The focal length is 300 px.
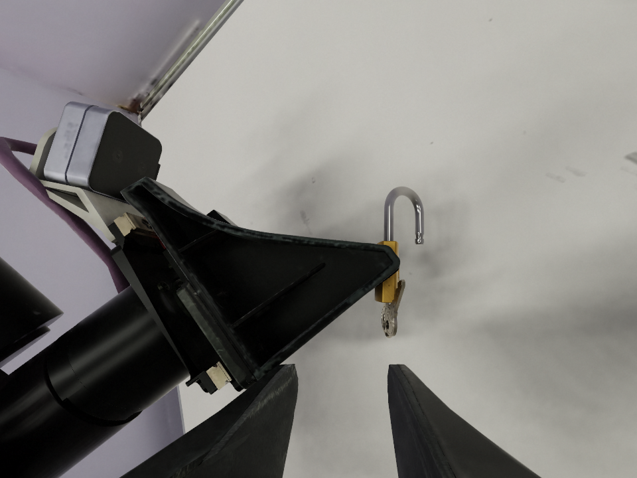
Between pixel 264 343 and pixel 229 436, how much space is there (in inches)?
2.99

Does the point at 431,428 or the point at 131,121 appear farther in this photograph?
the point at 131,121

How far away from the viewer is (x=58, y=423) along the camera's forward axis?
14.9cm

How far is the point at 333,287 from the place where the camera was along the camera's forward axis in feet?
0.476

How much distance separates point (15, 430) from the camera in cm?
14.9

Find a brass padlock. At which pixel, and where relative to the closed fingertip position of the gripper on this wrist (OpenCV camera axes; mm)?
(388, 216), offset (29, -58, 45)

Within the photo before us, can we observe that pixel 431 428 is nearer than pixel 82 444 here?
Yes

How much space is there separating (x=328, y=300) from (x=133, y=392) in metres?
0.100

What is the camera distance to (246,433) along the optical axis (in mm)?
74

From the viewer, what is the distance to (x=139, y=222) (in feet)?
0.497

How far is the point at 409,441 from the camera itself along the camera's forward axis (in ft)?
0.243

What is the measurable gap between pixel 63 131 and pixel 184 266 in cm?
9.3

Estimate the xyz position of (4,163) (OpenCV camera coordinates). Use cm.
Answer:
(-13.8, -3.3, 15.5)

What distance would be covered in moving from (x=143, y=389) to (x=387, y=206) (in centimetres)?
14.8

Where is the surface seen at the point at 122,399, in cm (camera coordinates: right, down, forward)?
(-8.9, 7.5, 15.3)

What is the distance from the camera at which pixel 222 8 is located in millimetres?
412

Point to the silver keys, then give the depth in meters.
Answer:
[388,313], 0.150 meters

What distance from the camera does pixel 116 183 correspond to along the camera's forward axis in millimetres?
171

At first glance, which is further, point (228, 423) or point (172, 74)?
point (172, 74)
